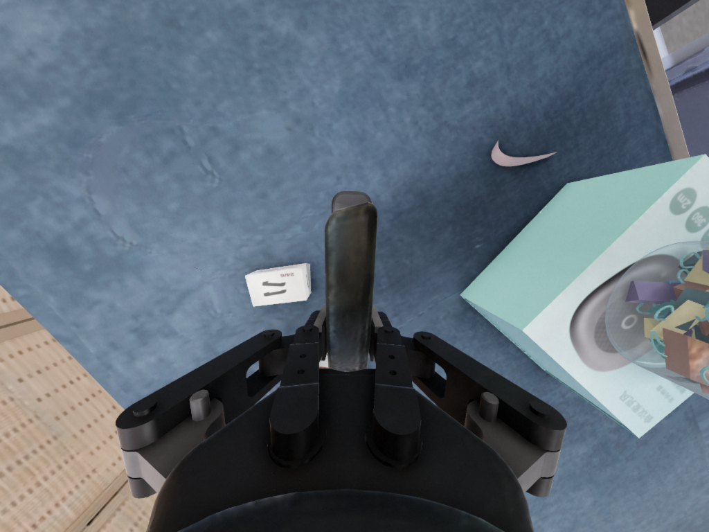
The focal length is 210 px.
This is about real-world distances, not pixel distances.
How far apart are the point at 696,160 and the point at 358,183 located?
0.838 ft

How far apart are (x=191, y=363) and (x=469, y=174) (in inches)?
16.16

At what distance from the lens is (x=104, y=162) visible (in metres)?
0.22

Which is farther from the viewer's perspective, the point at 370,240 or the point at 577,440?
the point at 577,440

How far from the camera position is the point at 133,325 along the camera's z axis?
0.25 m

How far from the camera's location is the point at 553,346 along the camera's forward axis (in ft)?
0.56

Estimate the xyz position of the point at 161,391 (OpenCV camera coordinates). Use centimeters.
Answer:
(-6.3, 4.1, 6.8)

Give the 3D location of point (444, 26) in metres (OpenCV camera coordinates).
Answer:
(0.091, -0.240, 0.207)

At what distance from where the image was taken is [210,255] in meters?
0.24

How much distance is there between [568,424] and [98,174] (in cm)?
67.4

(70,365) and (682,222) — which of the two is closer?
(682,222)

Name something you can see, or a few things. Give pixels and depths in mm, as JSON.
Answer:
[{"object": "black stapler", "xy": [349, 231], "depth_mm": 96}, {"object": "small white box", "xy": [291, 289], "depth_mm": 222}, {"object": "pink strip", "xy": [498, 155], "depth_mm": 224}]

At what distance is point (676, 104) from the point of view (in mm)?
304

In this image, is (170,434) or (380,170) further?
(380,170)

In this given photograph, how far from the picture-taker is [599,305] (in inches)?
6.44

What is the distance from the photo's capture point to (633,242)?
0.15m

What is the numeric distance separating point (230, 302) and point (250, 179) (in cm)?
14.7

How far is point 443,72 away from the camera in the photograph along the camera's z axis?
21.4cm
